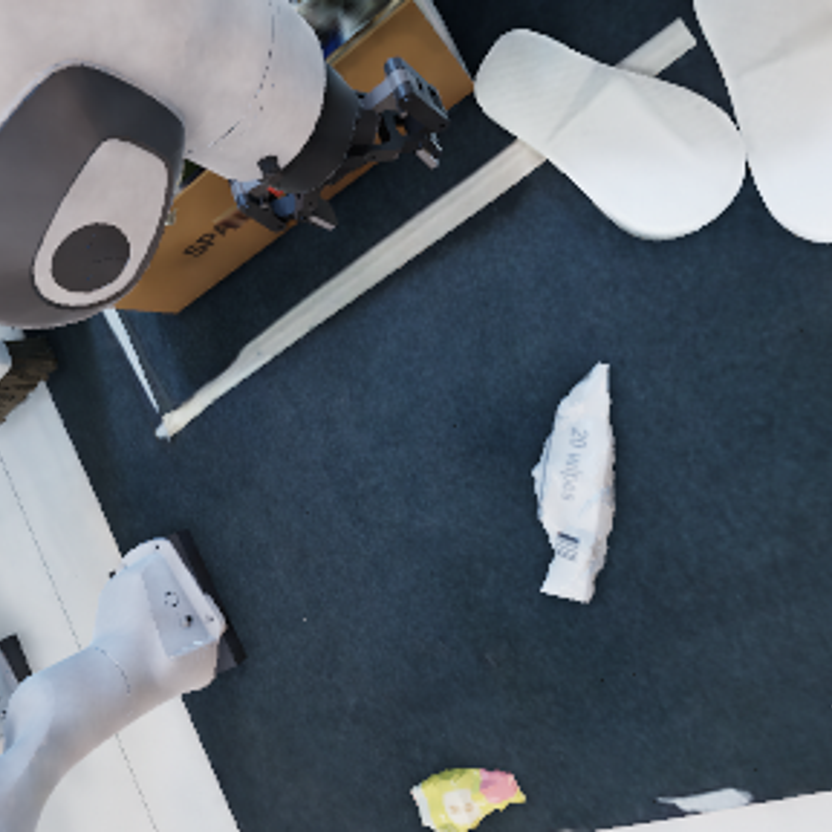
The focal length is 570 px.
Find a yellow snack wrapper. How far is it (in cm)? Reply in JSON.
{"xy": [437, 793], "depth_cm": 67.6}
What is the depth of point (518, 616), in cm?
62.9
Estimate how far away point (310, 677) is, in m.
0.762
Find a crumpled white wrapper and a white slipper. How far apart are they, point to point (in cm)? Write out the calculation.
Crumpled white wrapper: pixel (573, 483), depth ≈ 57.0 cm
White slipper: pixel (651, 180), depth ≈ 53.0 cm
Difference across the image ≈ 29.2 cm
Depth difference = 57.0 - 53.0 = 4.0 cm
Distance = √(difference across the image² + depth difference²) = √(29.2² + 4.0²) = 29.5 cm
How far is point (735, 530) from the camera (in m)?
0.531
